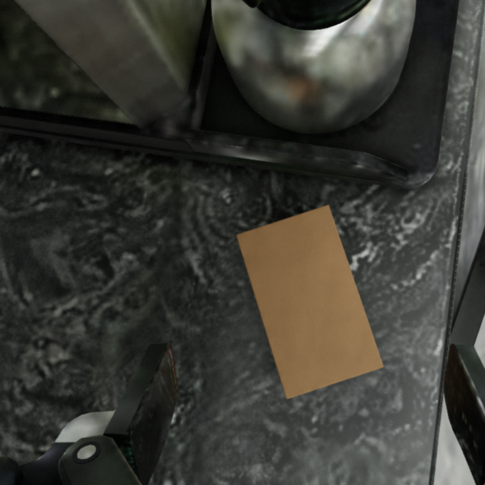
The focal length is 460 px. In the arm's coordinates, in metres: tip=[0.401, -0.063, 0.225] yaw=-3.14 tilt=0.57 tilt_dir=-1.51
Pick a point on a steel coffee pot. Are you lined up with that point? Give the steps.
Steel coffee pot: pixel (294, 42)
Going straight down, the gripper lands at: (318, 326)
Gap right in the picture: about -0.016 m
Gap up in the picture: about 0.199 m
Picture right, in the arm's axes = (cos(yaw), sin(yaw)) = (cos(-3.14), sin(-3.14)) = (-1.000, -0.002)
Picture up, in the arm's axes = (-sin(yaw), cos(yaw)) = (0.002, -1.000)
Move = gap right * picture right + gap up * picture up = -0.016 * (-1.000, -0.002) + 0.199 * (0.002, -1.000) = (0.016, -0.199) m
New position = tip + move = (0.401, -0.063) + (0.016, -0.199) = (0.417, -0.262) m
Distance to move = sqrt(0.016^2 + (-0.199)^2) = 0.200 m
Lined up (within 0.02 m)? 0.200 >= 0.02, so no
